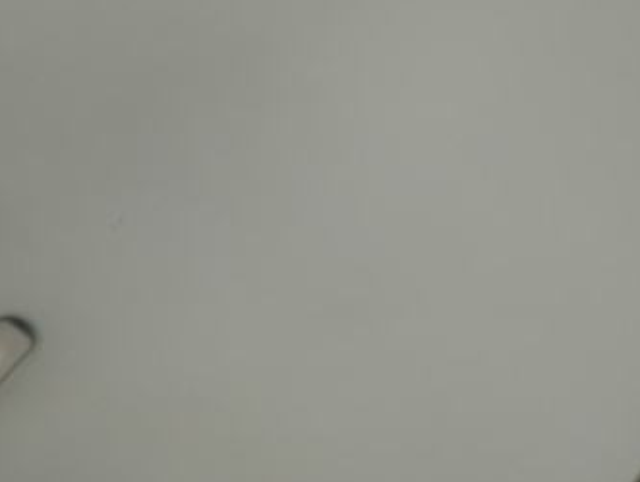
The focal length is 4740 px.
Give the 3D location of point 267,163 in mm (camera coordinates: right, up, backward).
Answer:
(-56, 83, -5057)

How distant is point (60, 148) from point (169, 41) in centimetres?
19.5

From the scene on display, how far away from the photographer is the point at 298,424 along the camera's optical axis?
191.51 inches

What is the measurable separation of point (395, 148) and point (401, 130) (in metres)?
0.03

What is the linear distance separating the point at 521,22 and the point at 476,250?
324mm

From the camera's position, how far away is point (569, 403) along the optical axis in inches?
194.32

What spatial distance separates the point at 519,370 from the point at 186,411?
1.183 feet

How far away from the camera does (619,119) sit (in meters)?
5.17

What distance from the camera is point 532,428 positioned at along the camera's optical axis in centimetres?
490.9

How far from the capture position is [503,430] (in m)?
4.90

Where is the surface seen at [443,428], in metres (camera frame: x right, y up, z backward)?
(0.128, -0.193, -4.891)

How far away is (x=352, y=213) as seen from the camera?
5.04 meters

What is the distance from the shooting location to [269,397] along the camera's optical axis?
16.005 ft

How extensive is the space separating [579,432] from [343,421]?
248 millimetres

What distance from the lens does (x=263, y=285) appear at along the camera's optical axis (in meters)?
4.96

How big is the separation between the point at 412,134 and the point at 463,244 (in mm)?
151

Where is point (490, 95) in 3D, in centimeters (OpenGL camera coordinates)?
(18.5, 15.8, -516.1)

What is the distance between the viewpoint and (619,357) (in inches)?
196.13
